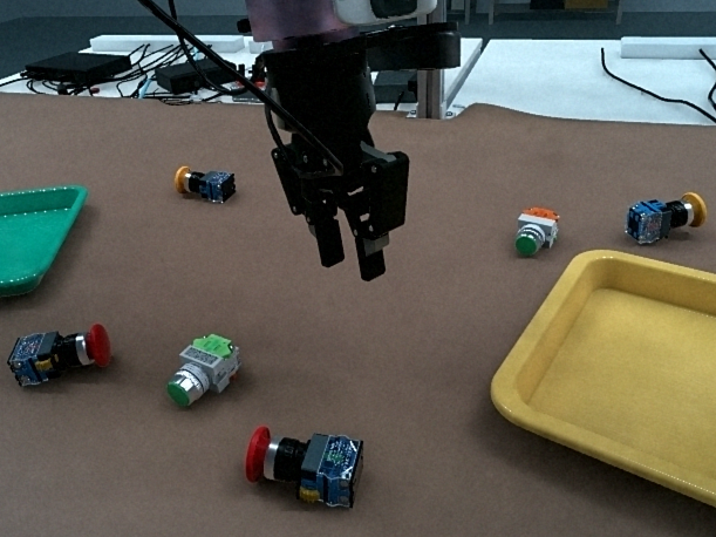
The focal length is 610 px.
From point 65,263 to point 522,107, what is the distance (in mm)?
822

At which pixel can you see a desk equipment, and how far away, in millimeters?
(65, 63), 1499 millimeters

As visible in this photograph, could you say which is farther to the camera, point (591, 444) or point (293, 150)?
point (293, 150)

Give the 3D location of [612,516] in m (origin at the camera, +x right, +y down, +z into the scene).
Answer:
(0.165, 0.161, 0.412)

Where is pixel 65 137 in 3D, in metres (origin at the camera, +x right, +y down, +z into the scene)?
(-0.540, -0.241, 1.109)

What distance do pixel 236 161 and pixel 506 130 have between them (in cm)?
44.4

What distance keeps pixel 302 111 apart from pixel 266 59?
4.5 cm

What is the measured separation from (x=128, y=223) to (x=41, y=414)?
34.4 cm

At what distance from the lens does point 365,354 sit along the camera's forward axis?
558mm

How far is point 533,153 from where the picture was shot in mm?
928

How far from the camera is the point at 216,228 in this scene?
2.555 feet

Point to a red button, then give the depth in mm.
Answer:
(315, 473), 414 mm

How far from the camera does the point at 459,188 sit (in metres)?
0.839

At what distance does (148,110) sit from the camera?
122.0 cm

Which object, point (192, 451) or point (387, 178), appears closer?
point (387, 178)

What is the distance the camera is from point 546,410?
0.487 m

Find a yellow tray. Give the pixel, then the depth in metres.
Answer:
(614,357), 0.536 metres

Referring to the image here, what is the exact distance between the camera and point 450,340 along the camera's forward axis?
56.9 centimetres

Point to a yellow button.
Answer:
(210, 190)

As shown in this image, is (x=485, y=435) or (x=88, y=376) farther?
(x=88, y=376)

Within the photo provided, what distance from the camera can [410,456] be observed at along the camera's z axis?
0.460 m

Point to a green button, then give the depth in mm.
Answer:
(197,375), 507 mm
